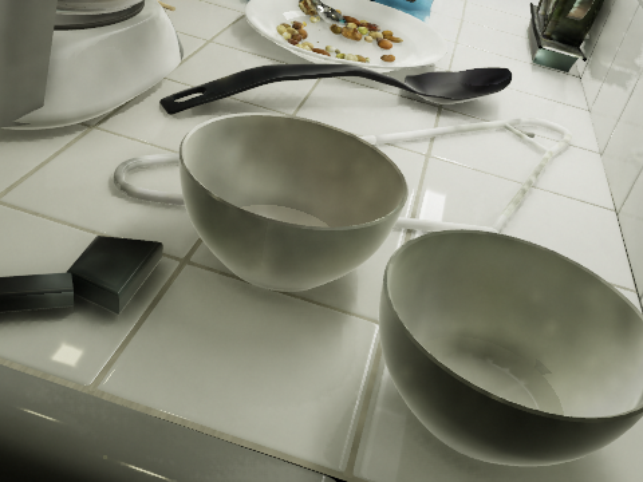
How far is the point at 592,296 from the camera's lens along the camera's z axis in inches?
13.37

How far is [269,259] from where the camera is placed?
1.097ft

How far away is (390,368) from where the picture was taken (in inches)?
11.59

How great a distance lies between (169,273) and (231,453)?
0.384ft

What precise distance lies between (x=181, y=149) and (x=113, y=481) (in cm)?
16.5

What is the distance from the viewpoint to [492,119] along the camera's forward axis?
0.65 metres

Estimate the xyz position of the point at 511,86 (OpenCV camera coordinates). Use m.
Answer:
(0.197, -0.161, 0.745)

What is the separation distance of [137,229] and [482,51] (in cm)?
56.6

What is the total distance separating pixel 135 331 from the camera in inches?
12.93

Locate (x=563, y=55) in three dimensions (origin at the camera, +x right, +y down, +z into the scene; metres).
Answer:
(0.272, -0.209, 0.806)

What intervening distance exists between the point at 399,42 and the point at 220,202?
1.587ft

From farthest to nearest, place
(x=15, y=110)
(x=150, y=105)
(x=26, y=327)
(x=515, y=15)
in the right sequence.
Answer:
(x=515, y=15) > (x=150, y=105) > (x=15, y=110) > (x=26, y=327)

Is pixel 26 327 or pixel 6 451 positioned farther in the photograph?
pixel 26 327

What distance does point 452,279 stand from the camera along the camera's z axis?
1.169ft

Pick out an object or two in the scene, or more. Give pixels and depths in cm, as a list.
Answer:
- smaller white bowl [300, 228]: 32.0 cm
- long thin whitish strip [410, 222]: 45.3 cm
- larger white bowl [457, 343]: 35.7 cm
- silver spoon [331, 19]: 76.7 cm
- black serving spoon [444, 90]: 67.2 cm
- black scraper [103, 265]: 33.7 cm

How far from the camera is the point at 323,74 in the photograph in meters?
0.57

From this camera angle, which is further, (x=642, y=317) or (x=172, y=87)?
(x=172, y=87)

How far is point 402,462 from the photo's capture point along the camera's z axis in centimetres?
29.8
